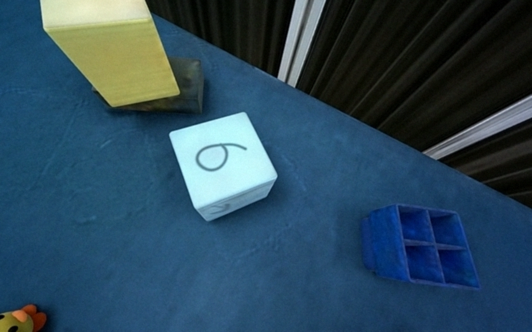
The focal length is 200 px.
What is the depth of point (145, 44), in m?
0.169
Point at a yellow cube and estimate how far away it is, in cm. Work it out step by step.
Location: (109, 31)
Edges: (72, 61), (156, 29)
Apparent size = sqrt((156 - 72)^2 + (61 - 29)^2) = 90 px
True size: about 7.2 cm
Distance from the camera = focal length * true size / apparent size = 200 * 7.2 / 90 = 16.0 cm
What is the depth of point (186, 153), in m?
0.162
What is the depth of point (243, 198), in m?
0.183
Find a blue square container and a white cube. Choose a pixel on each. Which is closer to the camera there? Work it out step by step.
Blue square container: at (414, 252), depth: about 18.7 cm
White cube: at (220, 161), depth: about 16.3 cm
Comparison: 16.3 < 18.7
Answer: white cube
